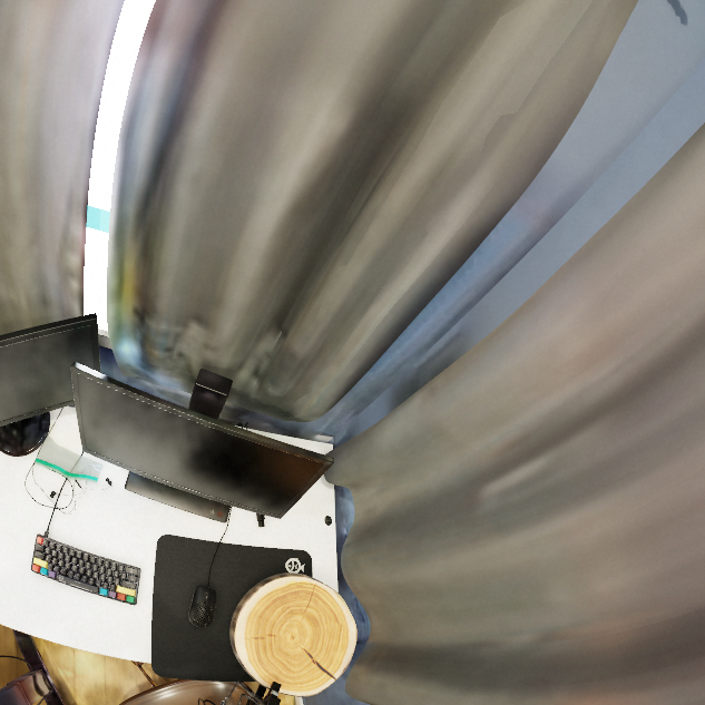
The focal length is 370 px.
[request] Please tell me the depth of the black monitor near (168, 467) as seen from the camera.
A) 1.549 metres
B) 0.775 metres
C) 0.194 metres
D) 0.388 metres
[reply] B
[request] From where the camera is, is the translucent plastic bag near (56, 461) the more distant one compared to the spot at (86, 566)?
A) No
B) Yes
[reply] B
[request] Can you tell how far the black desk mat near (187, 568) is from the camera?
A) 3.328 metres
B) 1.629 metres
C) 0.797 metres
D) 6.802 metres
[reply] C
[request] Checking: how far is the black keyboard near (90, 577) from the black monitor near (168, 467)?
A) 0.259 metres
B) 0.120 metres
C) 0.176 metres
D) 0.381 metres
[reply] D
